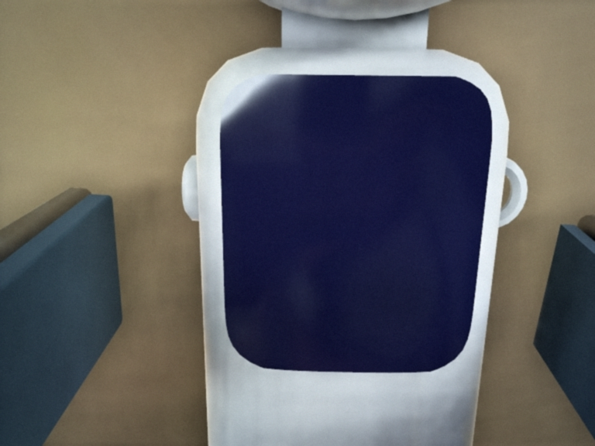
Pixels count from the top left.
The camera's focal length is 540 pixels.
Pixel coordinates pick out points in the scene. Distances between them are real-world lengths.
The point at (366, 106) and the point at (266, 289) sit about 0.024 metres from each other.
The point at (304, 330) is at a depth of 0.064 metres.
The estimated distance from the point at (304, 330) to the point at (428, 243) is 0.018 metres.
